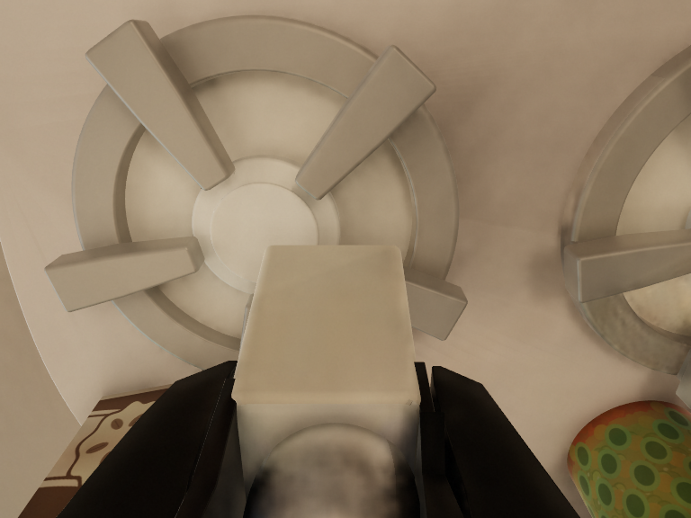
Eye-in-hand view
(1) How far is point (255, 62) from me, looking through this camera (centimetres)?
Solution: 14.3
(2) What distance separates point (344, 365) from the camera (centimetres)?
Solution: 7.8
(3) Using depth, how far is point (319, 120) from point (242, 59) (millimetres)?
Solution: 30
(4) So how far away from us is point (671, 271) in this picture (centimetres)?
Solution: 15.5
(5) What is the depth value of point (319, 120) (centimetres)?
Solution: 15.6
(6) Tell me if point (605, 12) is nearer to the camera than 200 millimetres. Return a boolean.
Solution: True
